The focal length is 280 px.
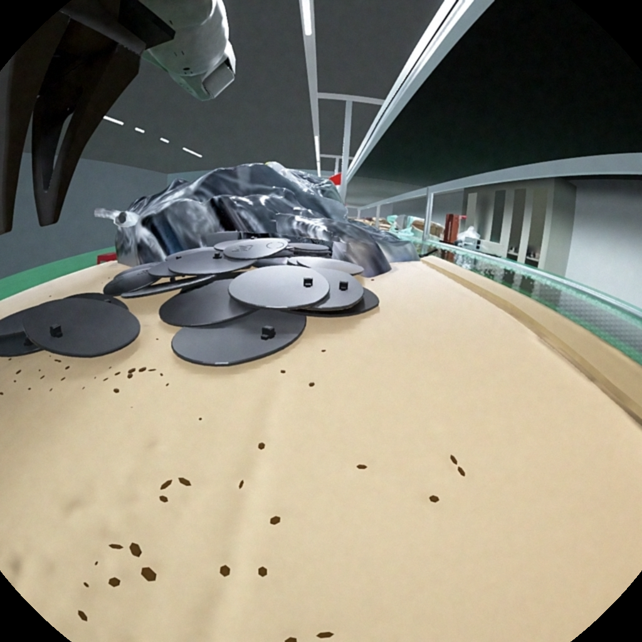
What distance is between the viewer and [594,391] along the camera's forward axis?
2.48 inches

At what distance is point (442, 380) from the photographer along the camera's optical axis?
0.088 metres

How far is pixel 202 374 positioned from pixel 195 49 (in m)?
0.361

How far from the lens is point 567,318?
4.11 inches

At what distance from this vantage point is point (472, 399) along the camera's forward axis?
7.6 centimetres

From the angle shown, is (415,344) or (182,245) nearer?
(415,344)

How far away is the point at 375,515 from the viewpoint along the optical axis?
0.148 feet

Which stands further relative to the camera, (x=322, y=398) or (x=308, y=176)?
(x=308, y=176)

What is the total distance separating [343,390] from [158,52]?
39.6 cm

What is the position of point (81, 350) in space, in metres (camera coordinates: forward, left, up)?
(0.081, 0.094, -0.012)

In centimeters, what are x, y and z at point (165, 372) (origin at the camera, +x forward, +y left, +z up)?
(9.2, 5.7, -1.9)

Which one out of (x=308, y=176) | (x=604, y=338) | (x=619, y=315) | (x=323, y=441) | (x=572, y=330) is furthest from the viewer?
(x=308, y=176)

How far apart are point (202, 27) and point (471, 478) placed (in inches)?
15.36

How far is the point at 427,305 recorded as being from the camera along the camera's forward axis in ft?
0.531

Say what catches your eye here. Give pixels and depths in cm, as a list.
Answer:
- dark grey oval disc [91, 336]: 9.3 cm

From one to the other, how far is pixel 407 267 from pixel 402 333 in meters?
0.175

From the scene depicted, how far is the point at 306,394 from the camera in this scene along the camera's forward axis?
86 millimetres

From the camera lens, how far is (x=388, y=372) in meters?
0.096
